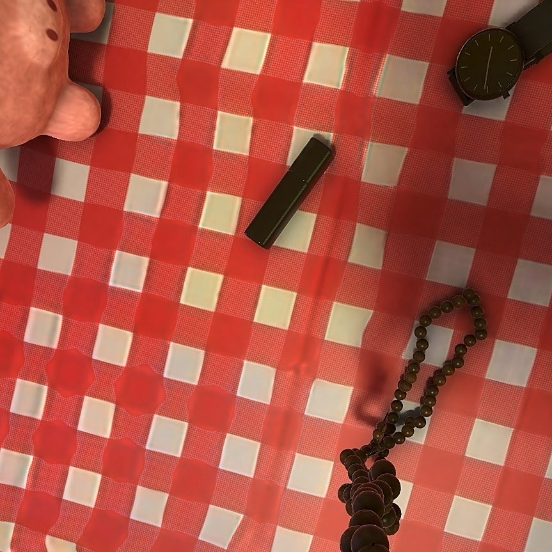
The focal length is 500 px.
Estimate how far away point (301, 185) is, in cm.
30.9
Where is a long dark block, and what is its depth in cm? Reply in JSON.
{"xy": [313, 154], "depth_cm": 30.7}
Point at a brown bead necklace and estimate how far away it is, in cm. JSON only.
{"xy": [365, 529], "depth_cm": 10.4}
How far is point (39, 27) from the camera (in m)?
0.26
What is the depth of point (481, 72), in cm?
28.7
